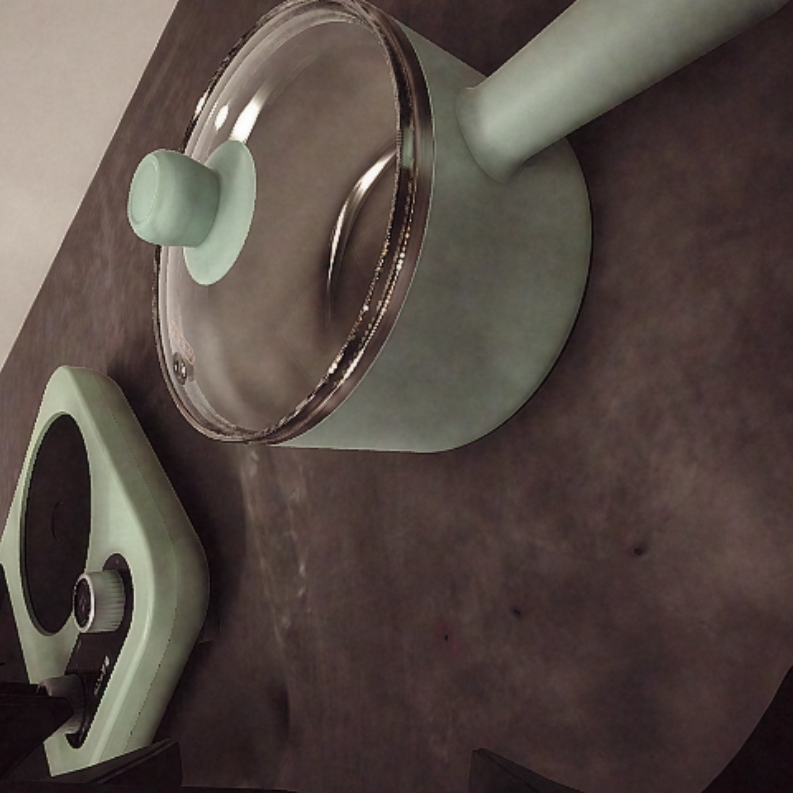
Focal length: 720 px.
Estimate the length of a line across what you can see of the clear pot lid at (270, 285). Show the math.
Real size ~ 15.4 cm
Edges: (270, 11), (270, 439)
Apparent size = 439 - 11 = 428 px
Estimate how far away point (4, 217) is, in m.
0.72
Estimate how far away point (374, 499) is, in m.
0.33
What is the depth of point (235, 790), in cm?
3.8
